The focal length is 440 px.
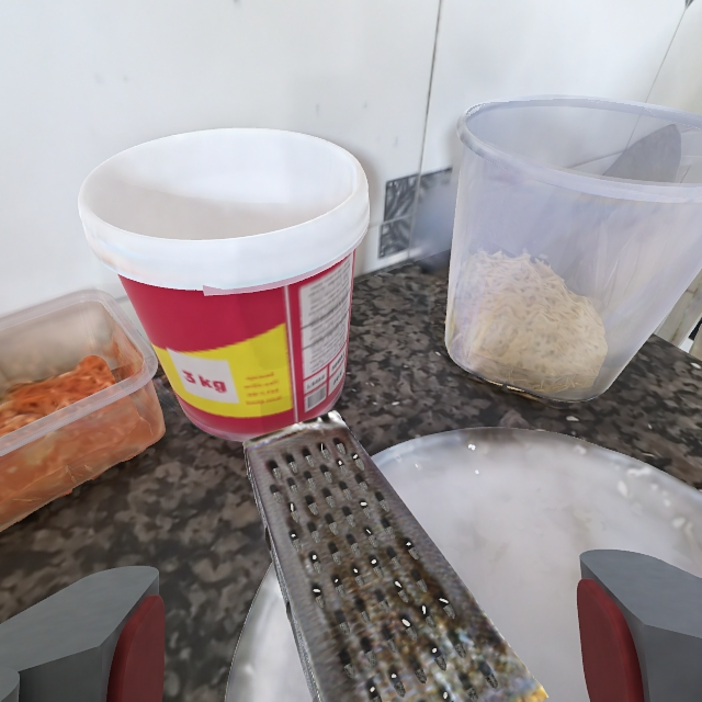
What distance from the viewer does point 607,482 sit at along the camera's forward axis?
0.33 meters

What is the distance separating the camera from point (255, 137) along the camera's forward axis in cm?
35.0

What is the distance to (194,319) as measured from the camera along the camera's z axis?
0.26m

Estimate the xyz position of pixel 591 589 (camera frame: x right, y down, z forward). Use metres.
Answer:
(0.054, 0.053, 0.098)

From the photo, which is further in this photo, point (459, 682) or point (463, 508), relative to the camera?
point (463, 508)

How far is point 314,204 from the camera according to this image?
0.37 meters

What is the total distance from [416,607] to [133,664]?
152 mm

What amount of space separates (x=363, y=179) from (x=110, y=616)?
0.853 ft

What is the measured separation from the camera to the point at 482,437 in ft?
1.13

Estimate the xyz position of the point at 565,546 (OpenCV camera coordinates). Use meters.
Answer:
(0.143, 0.130, 0.293)

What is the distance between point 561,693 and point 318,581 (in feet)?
0.49

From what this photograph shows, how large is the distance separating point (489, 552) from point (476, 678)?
0.364ft

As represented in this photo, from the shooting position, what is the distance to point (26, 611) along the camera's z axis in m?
0.09

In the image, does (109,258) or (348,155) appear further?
(348,155)

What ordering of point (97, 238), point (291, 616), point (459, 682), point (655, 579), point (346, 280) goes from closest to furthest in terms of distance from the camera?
1. point (655, 579)
2. point (459, 682)
3. point (291, 616)
4. point (97, 238)
5. point (346, 280)

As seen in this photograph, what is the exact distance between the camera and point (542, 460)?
339 mm

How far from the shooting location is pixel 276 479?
0.25 metres
